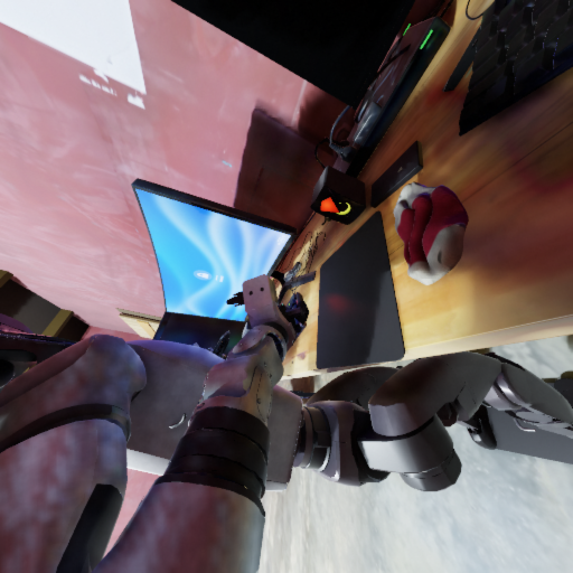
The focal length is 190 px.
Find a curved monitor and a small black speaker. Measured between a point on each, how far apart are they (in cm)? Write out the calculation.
Curved monitor: pixel (218, 253), depth ≈ 57.3 cm
Small black speaker: pixel (345, 200), depth ≈ 38.8 cm
Gap across the image ≈ 33.2 cm
Depth gap = 57.3 - 38.8 = 18.5 cm
Total distance = √(gap across the image² + depth gap²) = √(33.2² + 18.5²) = 38.0 cm
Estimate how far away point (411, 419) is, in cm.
26.5
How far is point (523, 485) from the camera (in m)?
0.568
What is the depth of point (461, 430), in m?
0.731
